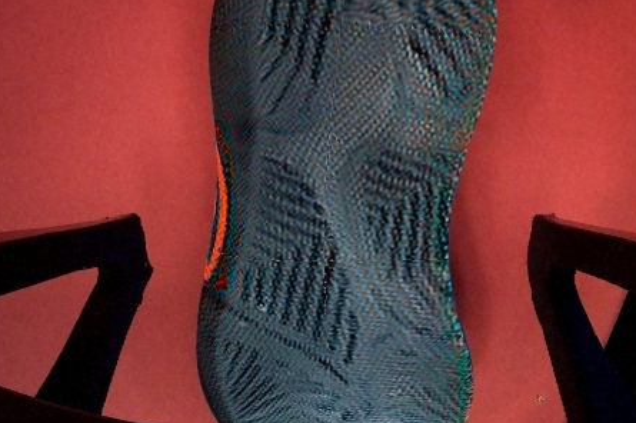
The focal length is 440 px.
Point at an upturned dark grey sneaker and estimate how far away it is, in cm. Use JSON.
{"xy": [329, 96], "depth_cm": 12.7}
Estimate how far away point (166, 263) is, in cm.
16.3
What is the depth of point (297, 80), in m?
0.126
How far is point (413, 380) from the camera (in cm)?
14.8
